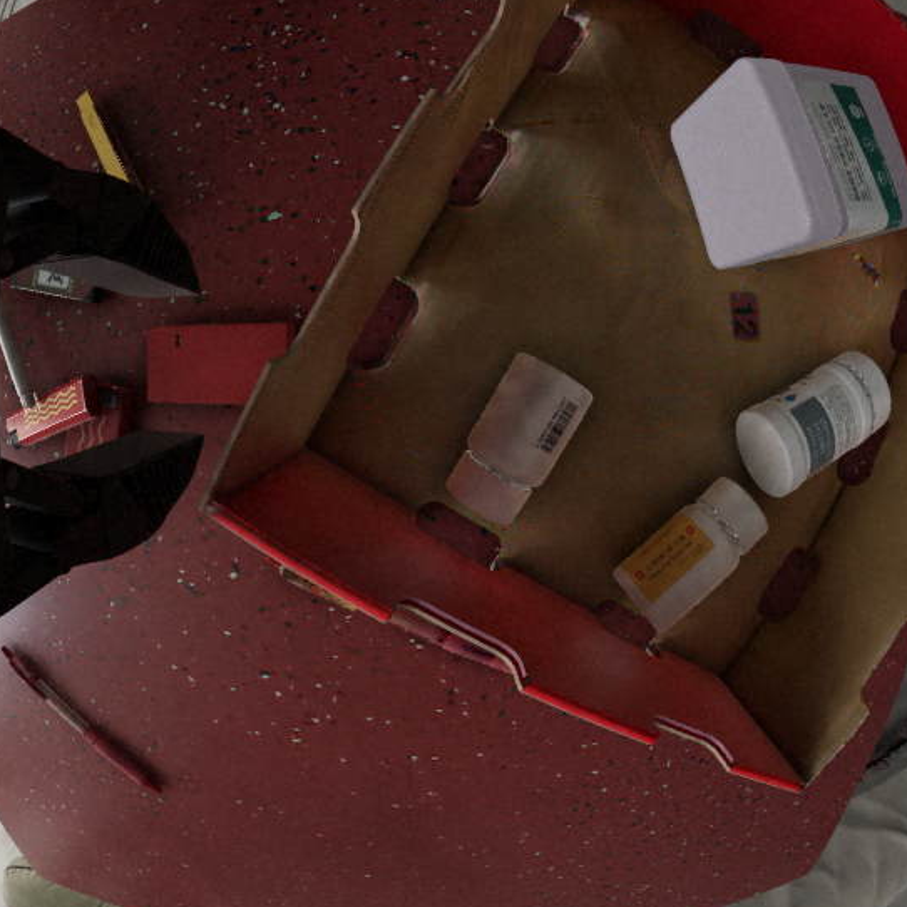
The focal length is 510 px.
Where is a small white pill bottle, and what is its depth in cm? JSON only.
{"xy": [529, 394], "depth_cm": 17.3}
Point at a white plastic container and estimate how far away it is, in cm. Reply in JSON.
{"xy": [845, 134], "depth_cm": 11.3}
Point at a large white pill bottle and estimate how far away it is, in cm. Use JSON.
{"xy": [763, 435], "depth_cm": 17.0}
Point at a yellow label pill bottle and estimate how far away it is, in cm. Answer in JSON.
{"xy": [708, 543], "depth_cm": 16.9}
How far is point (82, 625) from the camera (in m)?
0.244
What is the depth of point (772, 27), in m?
0.143
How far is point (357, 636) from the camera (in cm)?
22.6
